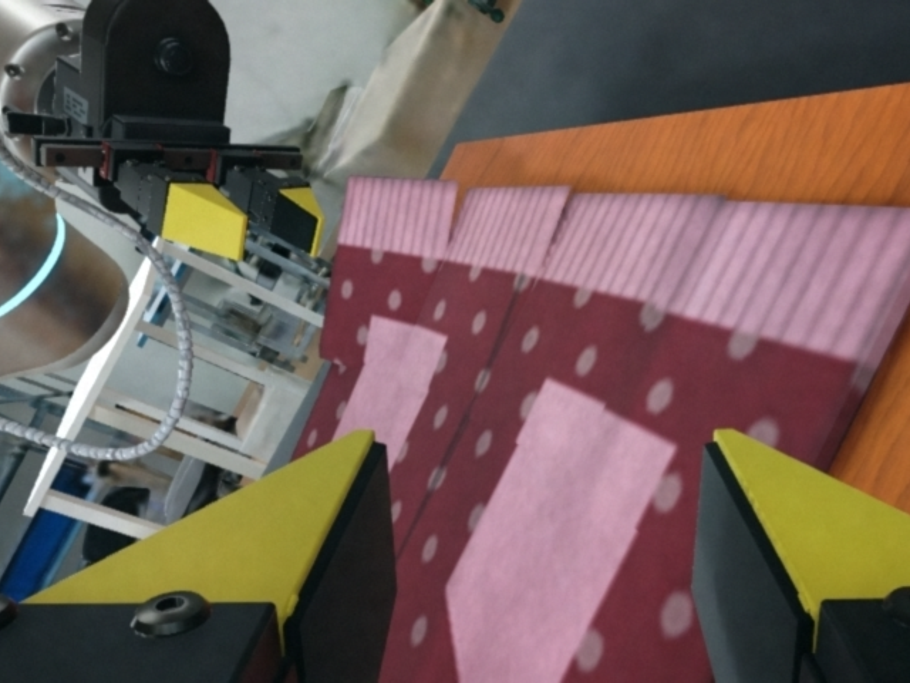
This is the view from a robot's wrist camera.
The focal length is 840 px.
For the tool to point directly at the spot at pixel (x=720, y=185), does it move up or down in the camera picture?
Up
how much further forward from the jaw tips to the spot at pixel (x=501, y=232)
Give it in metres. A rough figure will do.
0.22 m
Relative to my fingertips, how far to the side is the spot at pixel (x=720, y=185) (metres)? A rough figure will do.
0.04 m right
